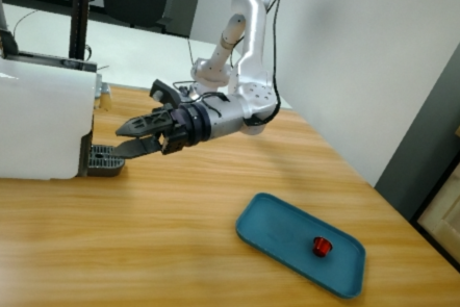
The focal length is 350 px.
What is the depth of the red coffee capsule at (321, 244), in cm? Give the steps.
True size ≈ 3.8 cm
Opposite edges: (313, 253), (327, 239)
Size in pixels = sqrt((327 - 313)^2 + (253 - 239)^2) = 20 px
Depth = focal length * true size / size in pixels = 350 * 3.8 / 20 = 66.5 cm
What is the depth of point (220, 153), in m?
0.891
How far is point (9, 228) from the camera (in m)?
0.535
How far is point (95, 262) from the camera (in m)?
0.519
